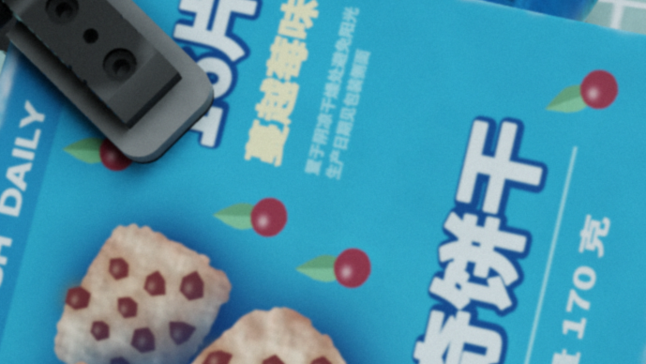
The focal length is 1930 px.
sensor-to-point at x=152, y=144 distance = 37 cm
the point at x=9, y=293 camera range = 37 cm
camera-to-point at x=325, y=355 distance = 37 cm
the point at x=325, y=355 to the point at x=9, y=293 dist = 6 cm
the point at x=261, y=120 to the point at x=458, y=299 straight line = 5 cm
